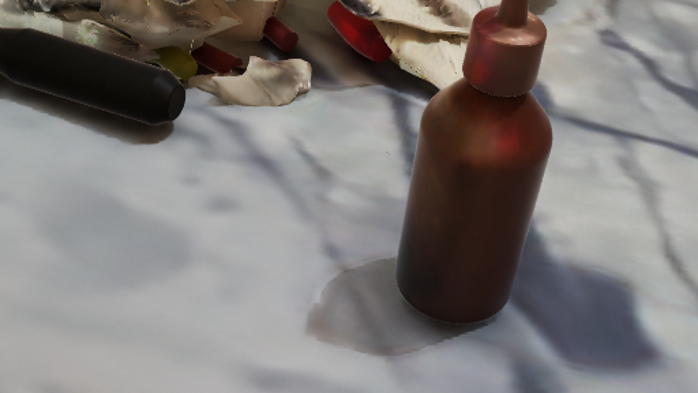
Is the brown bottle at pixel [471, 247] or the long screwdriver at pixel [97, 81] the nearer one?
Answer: The brown bottle.
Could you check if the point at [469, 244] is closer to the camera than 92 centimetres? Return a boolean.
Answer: True
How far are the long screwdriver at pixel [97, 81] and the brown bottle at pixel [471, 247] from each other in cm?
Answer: 18.8 centimetres.
